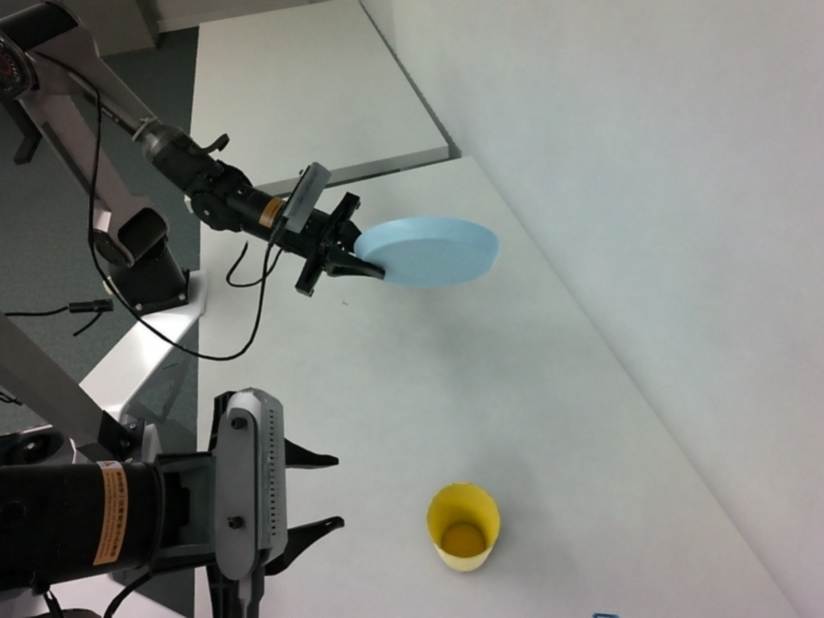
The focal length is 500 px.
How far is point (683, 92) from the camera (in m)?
0.474
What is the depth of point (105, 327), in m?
1.900
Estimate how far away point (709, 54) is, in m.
0.434
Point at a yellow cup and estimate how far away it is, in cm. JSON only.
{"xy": [467, 545], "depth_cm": 56.9}
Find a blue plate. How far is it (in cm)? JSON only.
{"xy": [414, 265], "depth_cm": 62.5}
